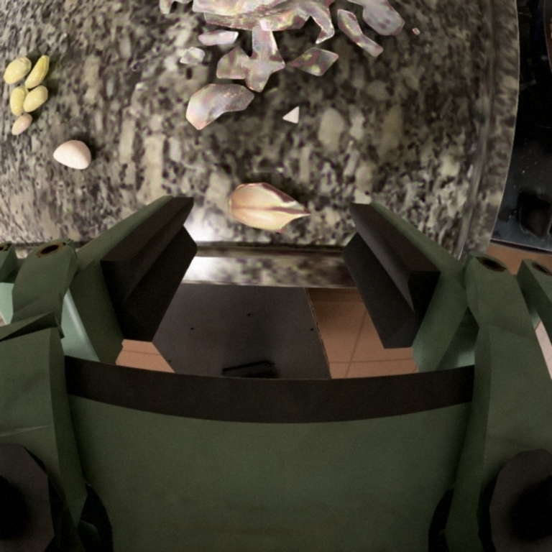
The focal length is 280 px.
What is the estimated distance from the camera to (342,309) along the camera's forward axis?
122.6 centimetres

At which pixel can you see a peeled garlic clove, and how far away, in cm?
[15,103], 8.1 cm

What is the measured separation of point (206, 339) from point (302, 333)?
0.969 ft

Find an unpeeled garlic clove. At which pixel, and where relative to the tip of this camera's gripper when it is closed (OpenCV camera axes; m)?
(270, 210), offset (0.000, -0.009, 0.018)

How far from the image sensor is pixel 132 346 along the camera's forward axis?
1349 mm

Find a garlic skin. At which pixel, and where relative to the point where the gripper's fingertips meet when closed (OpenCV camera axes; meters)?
(374,9), offset (0.048, -0.103, -0.022)

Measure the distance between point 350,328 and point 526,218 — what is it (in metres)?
1.14

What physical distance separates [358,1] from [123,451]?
0.531ft

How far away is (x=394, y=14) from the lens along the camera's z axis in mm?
79

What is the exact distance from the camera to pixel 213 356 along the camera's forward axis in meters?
0.86

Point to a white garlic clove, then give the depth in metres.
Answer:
(76, 159), 0.105 metres

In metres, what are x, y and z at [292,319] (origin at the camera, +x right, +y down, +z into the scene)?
(0.046, 0.125, 0.786)

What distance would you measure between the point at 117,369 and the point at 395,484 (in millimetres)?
28

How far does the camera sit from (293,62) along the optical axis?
0.10 m

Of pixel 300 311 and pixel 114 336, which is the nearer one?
pixel 114 336

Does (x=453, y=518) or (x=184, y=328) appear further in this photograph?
(x=184, y=328)

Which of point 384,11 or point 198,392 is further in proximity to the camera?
point 384,11

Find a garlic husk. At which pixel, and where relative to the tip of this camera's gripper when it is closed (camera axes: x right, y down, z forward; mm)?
[345,25], offset (33, -93, -16)

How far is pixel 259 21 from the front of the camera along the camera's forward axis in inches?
3.37

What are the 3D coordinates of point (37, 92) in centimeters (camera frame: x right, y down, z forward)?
(-12.5, -9.7, 8.3)

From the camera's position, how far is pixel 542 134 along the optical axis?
15.7cm

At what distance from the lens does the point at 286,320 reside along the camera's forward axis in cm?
78.7
